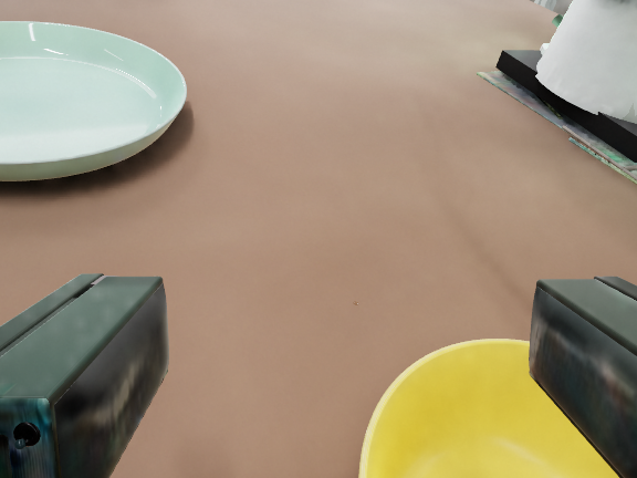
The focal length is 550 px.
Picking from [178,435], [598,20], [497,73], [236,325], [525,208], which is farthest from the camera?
[497,73]

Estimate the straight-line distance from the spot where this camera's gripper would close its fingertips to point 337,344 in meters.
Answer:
0.125

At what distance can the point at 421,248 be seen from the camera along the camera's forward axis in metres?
0.297

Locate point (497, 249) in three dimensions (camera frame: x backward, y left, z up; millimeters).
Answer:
(-308, -100, -6)

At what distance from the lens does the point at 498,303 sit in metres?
0.273

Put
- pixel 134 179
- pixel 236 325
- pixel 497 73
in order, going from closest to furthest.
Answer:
1. pixel 236 325
2. pixel 134 179
3. pixel 497 73

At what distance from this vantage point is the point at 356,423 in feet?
0.677

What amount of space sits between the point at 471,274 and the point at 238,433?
15.1cm

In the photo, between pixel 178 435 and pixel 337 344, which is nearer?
pixel 178 435

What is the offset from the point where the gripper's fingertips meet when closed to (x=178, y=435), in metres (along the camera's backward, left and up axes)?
(-0.076, 0.054, -0.054)

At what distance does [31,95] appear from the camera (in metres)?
0.341

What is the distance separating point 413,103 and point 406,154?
0.087 meters

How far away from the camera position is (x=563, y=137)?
441mm

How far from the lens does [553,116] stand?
0.466 meters

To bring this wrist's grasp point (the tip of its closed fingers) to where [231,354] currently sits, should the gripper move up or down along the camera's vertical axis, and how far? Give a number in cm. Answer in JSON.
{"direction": "down", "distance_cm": 3.3}

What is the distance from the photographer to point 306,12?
57.9 centimetres

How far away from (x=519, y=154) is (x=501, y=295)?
0.543 ft

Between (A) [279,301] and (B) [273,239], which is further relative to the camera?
(B) [273,239]

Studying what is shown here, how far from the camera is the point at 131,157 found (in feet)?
1.036

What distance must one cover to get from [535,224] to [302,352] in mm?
184

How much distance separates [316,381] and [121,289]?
0.140 meters

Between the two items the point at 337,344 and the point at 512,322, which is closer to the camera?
the point at 337,344

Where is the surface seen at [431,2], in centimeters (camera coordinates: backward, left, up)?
(-69.4, -14.3, 29.8)

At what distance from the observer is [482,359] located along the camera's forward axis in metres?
0.185

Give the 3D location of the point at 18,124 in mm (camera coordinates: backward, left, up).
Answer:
(-314, 174, 66)

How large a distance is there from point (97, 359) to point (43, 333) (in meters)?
0.010

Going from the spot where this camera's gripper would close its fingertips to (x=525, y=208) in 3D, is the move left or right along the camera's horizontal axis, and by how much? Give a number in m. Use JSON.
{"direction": "right", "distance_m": 0.125}
